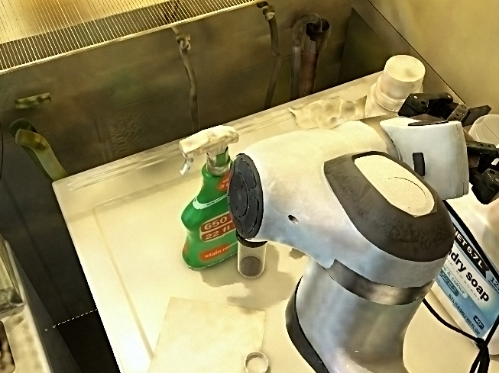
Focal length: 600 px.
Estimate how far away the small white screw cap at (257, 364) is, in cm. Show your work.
Actual span ≈ 3.4 cm
Edges: (243, 364), (268, 364)
Apparent span = 268 - 243 = 25 px
Distance = focal length · actual span / apparent span = 600 · 3.4 / 25 = 81.6 cm
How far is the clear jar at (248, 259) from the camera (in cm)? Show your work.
Actual span ≈ 4.1 cm
Edges: (237, 259), (265, 260)
Apparent span = √((265 - 237)² + (260 - 259)²) = 28 px
Distance = focal length · actual span / apparent span = 600 · 4.1 / 28 = 87.9 cm
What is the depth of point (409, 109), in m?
0.630
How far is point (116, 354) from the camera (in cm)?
84.4
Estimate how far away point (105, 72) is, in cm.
127.1
